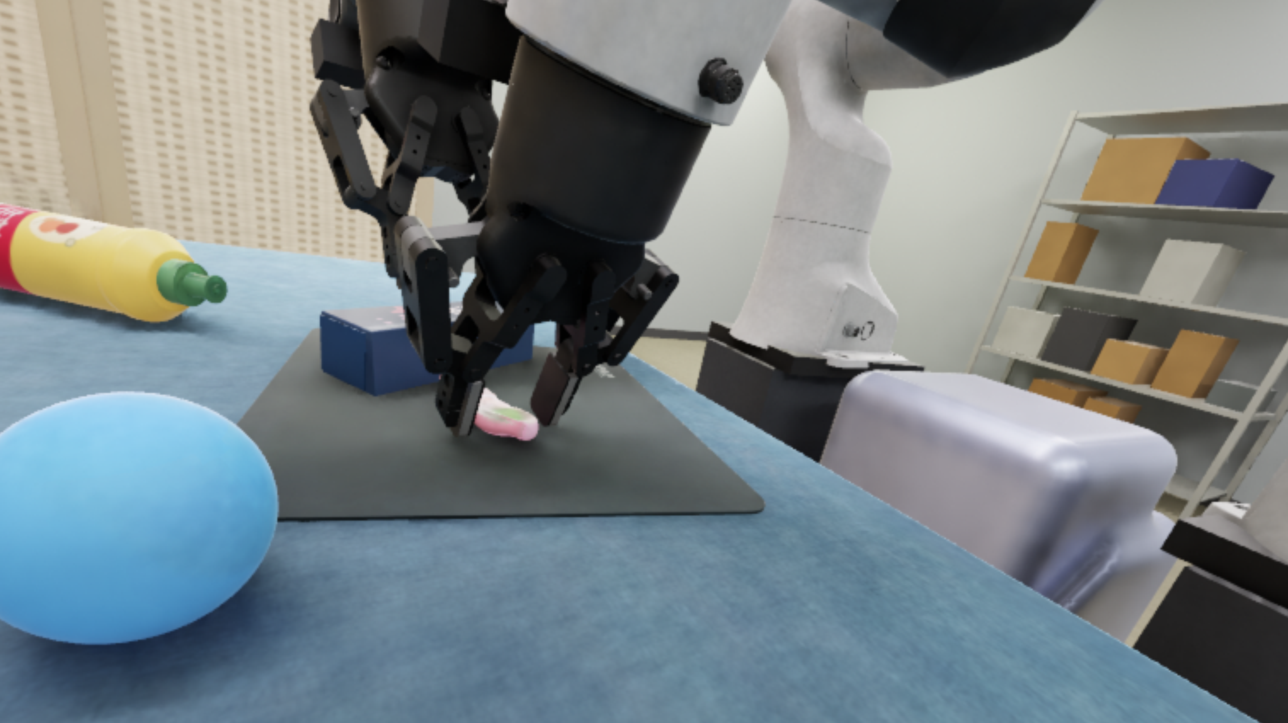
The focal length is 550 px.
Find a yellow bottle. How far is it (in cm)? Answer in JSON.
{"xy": [109, 284], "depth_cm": 35.5}
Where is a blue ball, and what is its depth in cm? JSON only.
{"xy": [167, 497], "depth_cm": 12.3}
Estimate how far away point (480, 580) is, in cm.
18.8
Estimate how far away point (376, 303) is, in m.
0.57
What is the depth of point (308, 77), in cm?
91.5
